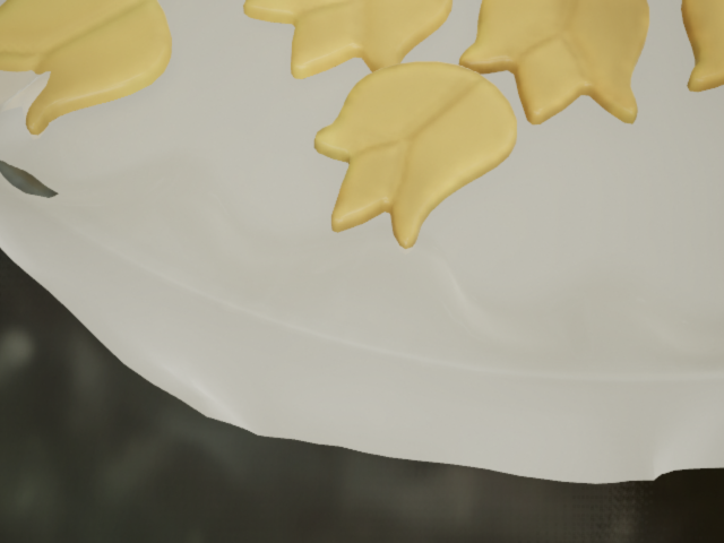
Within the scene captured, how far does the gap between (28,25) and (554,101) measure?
0.384 feet

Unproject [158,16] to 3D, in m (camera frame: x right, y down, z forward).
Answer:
(-0.045, -0.057, 0.292)

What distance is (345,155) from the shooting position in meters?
0.275

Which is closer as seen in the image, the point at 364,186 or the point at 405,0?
the point at 364,186

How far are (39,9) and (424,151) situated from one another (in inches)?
3.69

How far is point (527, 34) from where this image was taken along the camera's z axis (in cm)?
28.5

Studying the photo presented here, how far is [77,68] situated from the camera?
28.5 cm

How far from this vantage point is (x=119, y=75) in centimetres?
28.5

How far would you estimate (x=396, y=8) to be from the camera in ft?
0.953

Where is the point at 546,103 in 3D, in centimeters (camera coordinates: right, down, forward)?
(3.9, -3.6, 27.7)

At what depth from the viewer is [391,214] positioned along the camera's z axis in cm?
26.7

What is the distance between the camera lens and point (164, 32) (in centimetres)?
29.0

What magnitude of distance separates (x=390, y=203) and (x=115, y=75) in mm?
68

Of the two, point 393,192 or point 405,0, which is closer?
point 393,192

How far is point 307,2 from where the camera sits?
0.961 feet

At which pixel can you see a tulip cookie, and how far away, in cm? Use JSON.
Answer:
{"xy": [423, 123], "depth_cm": 27.6}

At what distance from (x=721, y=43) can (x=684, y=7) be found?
13 mm
